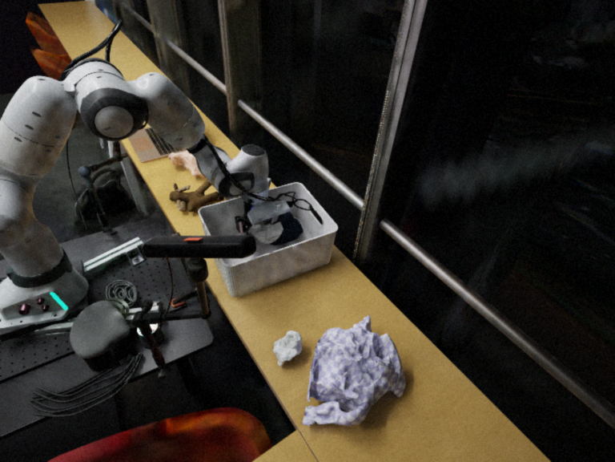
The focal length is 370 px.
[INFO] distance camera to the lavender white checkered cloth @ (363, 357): 915 mm.
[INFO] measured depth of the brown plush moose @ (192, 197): 1437 mm.
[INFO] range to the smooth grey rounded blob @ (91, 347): 902 mm.
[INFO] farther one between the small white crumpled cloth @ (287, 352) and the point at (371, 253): The point at (371, 253).
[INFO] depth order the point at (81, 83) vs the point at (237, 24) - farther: The point at (237, 24).
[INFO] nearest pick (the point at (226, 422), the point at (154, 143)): The point at (226, 422).
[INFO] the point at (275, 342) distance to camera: 1019 mm.
